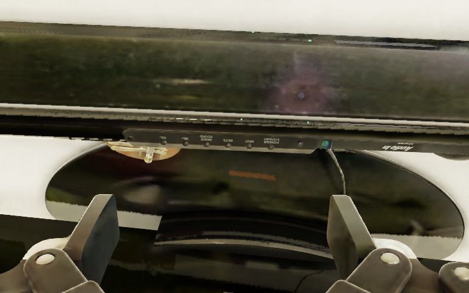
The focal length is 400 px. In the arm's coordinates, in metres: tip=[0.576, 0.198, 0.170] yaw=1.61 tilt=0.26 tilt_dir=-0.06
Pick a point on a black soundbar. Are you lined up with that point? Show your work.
Black soundbar: pixel (370, 88)
Going straight down, the gripper lands at: (229, 105)
Gap right in the image ≈ 0.082 m
Gap up in the image ≈ 0.007 m
Image right, in the arm's axes = (cos(yaw), sin(yaw)) = (cos(1.61), sin(1.61)) = (-0.039, 0.999)
Image up, in the arm's axes = (-sin(yaw), cos(yaw)) = (-0.999, -0.039)
Move = gap right × image right + gap up × image up = 0.082 × (-0.039, 0.999) + 0.007 × (-0.999, -0.039) = (-0.010, 0.082) m
Target = tip + move = (0.576, 0.198) + (-0.010, 0.082) = (0.566, 0.280) m
Distance to move = √((-0.010)² + 0.082²) = 0.083 m
Lined up (within 0.02 m)? 0.083 ≥ 0.02, so no
